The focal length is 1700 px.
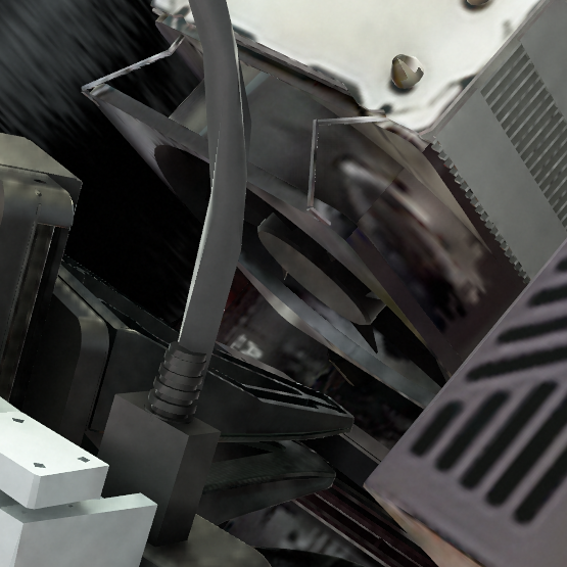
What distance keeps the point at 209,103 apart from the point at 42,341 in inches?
3.20

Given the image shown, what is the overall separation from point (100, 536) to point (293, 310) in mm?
165

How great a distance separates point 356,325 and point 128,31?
0.097 m

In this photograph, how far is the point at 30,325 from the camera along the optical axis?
0.325 m

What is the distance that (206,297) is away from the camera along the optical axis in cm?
26.3

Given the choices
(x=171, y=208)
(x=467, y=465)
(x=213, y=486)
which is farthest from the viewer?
(x=171, y=208)

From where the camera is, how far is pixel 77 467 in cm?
23.9

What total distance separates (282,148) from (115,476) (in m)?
0.085

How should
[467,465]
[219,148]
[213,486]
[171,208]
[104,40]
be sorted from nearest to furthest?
[467,465]
[219,148]
[213,486]
[104,40]
[171,208]

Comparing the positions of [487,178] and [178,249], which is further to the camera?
[178,249]

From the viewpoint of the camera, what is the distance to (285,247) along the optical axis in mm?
358

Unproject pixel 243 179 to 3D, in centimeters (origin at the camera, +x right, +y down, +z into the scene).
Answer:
(-0.6, -1.6, 26.0)

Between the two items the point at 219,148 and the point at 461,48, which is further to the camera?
the point at 461,48

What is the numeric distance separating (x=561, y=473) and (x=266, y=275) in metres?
0.197

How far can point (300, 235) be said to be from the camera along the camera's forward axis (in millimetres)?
352

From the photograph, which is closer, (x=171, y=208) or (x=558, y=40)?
(x=558, y=40)

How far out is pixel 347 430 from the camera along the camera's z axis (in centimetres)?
37.4

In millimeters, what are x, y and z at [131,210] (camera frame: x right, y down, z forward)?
(-40, -19, 445)

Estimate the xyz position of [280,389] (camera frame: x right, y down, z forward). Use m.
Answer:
(-0.001, 0.024, 0.376)

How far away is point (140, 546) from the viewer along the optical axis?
0.844 feet

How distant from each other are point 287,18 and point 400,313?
2.60 inches

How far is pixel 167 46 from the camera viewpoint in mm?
433

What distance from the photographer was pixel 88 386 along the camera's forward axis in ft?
1.019
